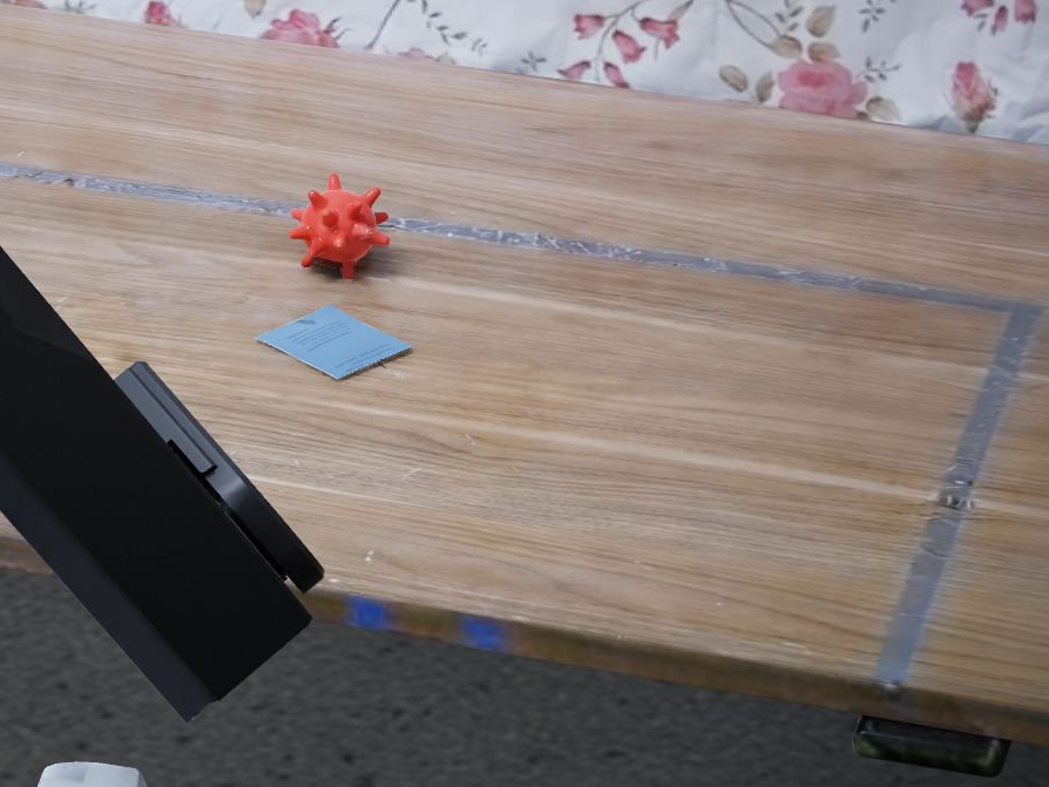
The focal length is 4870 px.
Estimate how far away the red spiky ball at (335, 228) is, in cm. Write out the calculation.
Real span ≈ 7.2 cm
Edges: (300, 263), (379, 188)
Span in pixels = √((379 - 300)² + (263 - 188)²) = 109 px
Depth = focal length × real span / span in pixels = 4870 × 7.2 / 109 = 321.7 cm
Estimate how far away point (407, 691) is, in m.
4.407
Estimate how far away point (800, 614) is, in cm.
281.6
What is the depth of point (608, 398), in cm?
304.8
